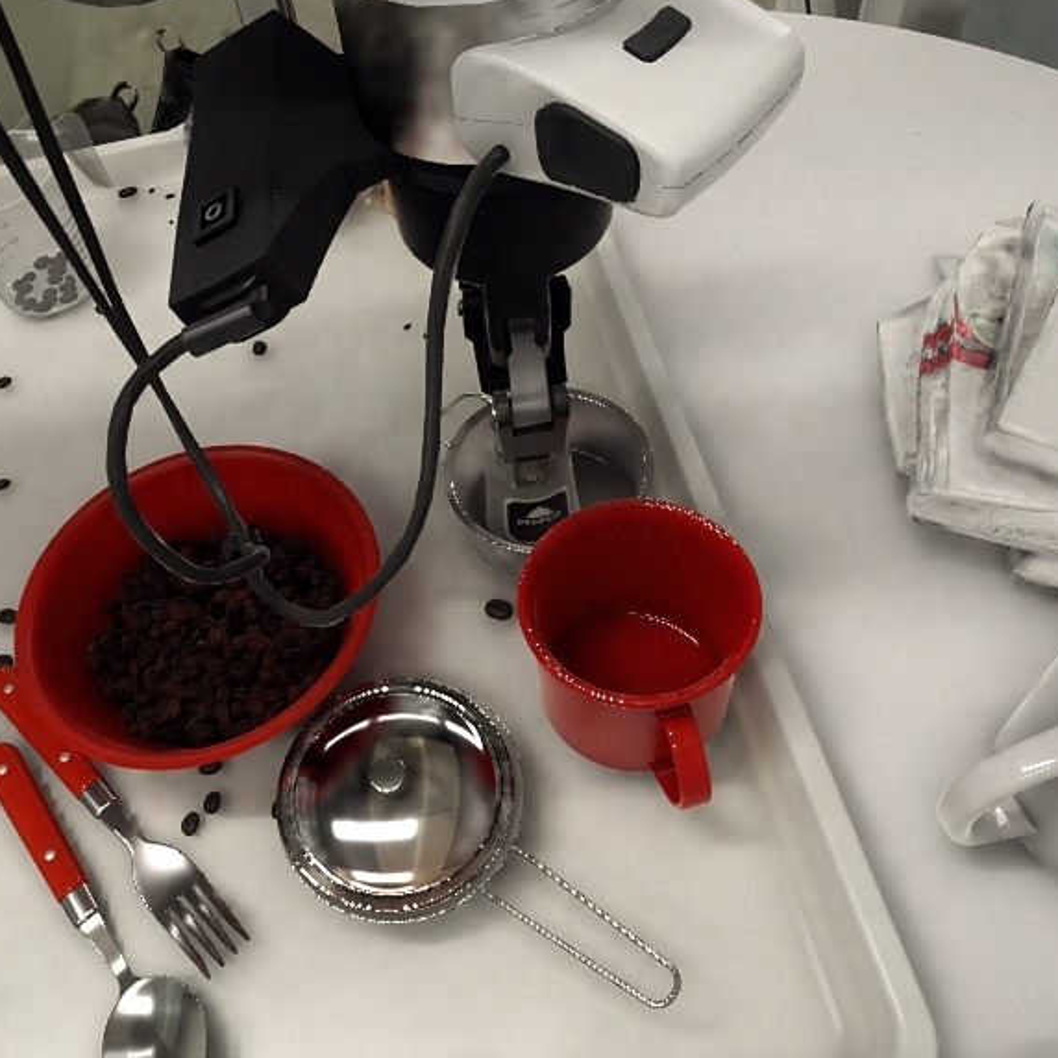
Operator: Does the red mug at (672, 579) surpass 140 mm in width?
Options: No | Yes
Robot: No
Operator: Of the spoon and the red bowl at (100, 553), which is a longer way from the camera?
Options: the spoon | the red bowl
Robot: the red bowl
